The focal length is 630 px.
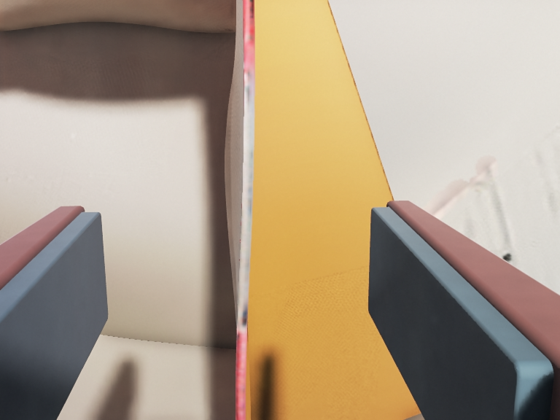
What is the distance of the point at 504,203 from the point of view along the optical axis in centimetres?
25.8

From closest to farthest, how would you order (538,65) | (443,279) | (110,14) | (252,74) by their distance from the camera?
1. (443,279)
2. (252,74)
3. (538,65)
4. (110,14)

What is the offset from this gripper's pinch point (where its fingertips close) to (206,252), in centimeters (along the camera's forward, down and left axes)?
(18.5, 1.1, 2.7)

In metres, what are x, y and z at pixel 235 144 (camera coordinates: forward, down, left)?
(0.198, -0.021, 0.014)

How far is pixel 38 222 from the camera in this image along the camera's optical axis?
0.095m

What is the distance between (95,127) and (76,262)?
0.745ft

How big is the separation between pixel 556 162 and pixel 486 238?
0.134ft

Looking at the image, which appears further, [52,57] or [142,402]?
[52,57]

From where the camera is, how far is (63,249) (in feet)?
0.276

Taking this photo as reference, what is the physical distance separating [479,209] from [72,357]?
0.208 metres

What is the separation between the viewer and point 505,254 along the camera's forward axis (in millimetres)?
260

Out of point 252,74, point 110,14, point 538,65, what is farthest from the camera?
point 110,14

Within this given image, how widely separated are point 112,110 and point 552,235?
20.3 centimetres

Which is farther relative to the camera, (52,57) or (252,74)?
(52,57)

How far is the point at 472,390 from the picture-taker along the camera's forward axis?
6.2 centimetres

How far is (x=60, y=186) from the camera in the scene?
0.313 meters

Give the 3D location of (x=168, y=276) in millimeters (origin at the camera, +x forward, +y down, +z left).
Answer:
(303, 32, 54)

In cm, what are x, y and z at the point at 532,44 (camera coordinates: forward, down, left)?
(24.8, -6.5, -9.9)

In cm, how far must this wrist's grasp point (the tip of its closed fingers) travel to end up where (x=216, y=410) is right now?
16.0

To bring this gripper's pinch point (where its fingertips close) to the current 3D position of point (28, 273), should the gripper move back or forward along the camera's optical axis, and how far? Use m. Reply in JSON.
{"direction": "back", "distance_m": 0.037}

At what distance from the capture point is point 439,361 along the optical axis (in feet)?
0.237

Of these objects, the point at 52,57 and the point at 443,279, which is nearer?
the point at 443,279

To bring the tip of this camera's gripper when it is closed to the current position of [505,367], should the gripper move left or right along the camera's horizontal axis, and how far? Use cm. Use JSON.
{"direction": "right", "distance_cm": 2.7}

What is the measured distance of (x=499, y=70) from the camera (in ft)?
0.828

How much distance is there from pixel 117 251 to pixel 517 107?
0.634ft

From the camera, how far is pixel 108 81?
0.980 ft

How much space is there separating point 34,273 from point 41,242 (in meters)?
0.012
